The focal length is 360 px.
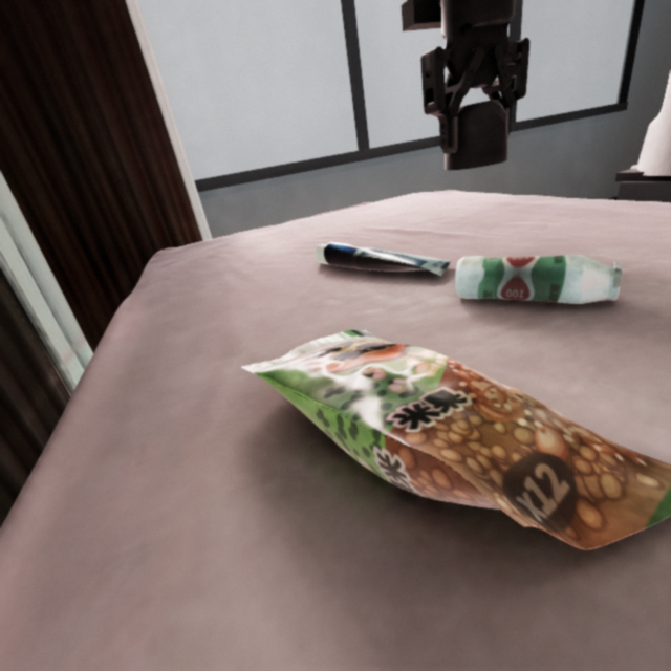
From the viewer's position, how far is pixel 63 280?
725 millimetres

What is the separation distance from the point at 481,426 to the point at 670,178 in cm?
77.8

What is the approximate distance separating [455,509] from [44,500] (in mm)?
203

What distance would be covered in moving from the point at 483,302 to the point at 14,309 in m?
0.419

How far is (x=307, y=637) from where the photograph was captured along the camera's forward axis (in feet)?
0.374

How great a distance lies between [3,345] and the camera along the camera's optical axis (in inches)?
11.64

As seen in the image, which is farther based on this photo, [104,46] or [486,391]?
[104,46]

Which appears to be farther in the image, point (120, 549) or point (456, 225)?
point (456, 225)

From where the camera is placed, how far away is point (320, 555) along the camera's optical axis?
0.450 ft

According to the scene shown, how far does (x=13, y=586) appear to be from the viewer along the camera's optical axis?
0.145m

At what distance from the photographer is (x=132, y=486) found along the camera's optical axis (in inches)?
7.26

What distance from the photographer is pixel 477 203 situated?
27.91 inches

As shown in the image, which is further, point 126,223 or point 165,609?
point 126,223

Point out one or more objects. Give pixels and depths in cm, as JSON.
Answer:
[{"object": "black dice cup", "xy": [478, 141], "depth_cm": 42.1}]

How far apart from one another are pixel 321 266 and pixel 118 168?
61.7 cm

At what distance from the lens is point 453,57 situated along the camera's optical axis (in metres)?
0.394

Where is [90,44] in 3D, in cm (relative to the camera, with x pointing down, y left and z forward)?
(-58.8, 49.5, 72.5)

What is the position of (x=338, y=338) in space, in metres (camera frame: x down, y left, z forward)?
(0.002, -0.002, 0.268)
